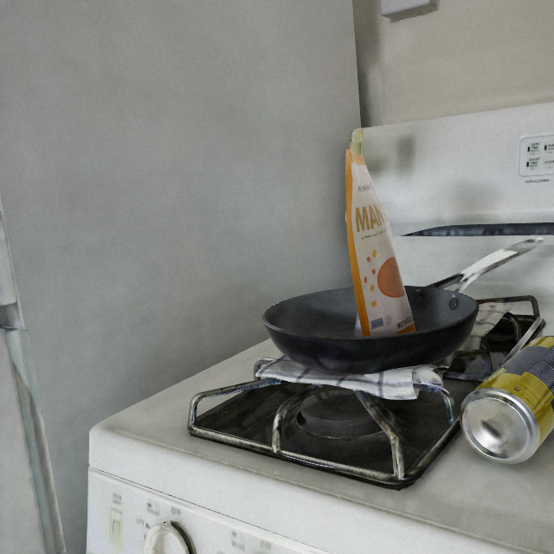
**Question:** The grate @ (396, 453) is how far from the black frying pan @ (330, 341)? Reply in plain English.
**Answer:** Roughly 10.9 cm.

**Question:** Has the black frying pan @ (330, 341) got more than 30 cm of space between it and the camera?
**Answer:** yes

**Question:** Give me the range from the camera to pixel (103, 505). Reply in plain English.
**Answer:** Maybe 51.1 cm.

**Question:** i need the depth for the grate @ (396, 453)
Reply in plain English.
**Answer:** Around 40.1 cm.

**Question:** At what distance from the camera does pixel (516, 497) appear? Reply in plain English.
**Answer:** The camera is 37.6 cm from pixel (516, 497).

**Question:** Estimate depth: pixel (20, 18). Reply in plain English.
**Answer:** I'd estimate 49.9 cm.

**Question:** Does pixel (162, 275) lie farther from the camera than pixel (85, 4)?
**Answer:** yes

